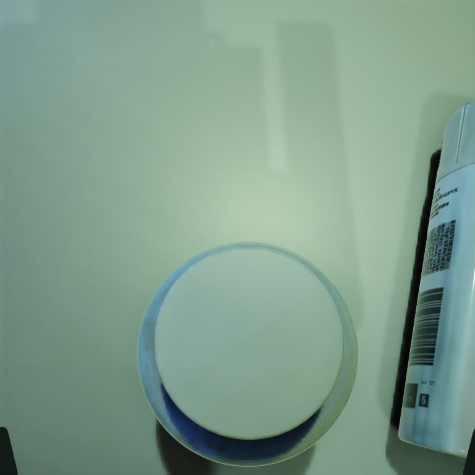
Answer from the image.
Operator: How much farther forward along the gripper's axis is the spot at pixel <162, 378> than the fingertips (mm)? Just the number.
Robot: 21
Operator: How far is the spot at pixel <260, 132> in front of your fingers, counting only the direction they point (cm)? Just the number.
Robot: 16.2
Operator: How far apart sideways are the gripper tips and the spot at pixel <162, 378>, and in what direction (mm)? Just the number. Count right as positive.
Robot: -16
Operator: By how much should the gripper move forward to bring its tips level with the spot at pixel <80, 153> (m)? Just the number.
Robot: 0.156
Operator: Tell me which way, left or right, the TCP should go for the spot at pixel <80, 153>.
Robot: left
